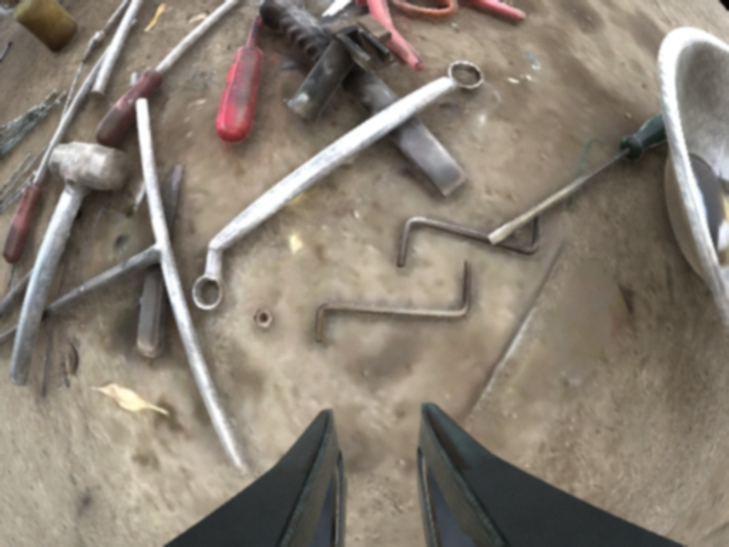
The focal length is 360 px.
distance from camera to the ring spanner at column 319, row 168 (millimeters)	238
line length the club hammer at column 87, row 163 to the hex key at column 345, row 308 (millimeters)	254
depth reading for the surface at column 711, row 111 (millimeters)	222
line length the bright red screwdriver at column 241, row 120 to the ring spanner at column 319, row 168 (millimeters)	76
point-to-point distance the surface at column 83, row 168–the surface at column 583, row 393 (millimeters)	458
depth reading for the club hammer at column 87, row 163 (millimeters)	230
